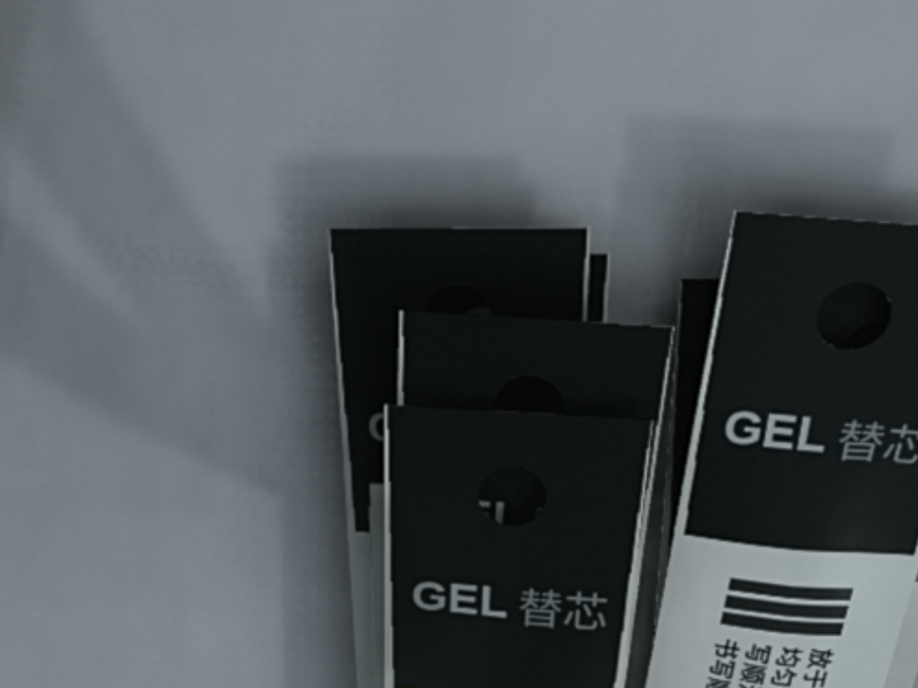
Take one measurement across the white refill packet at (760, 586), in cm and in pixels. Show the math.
Real span ≈ 2.7 cm
Edge pixels: (669, 559), (899, 629)
Span in pixels = sqrt((899 - 669)^2 + (629 - 559)^2) = 240 px
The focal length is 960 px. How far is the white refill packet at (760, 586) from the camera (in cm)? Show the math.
Distance from the camera = focal length * real span / span in pixels = 960 * 2.7 / 240 = 10.8 cm
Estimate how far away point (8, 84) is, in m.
0.102
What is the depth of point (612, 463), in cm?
9.5
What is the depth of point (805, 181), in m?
0.098
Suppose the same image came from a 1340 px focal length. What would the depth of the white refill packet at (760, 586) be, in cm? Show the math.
Distance from the camera = focal length * real span / span in pixels = 1340 * 2.7 / 240 = 15.1 cm
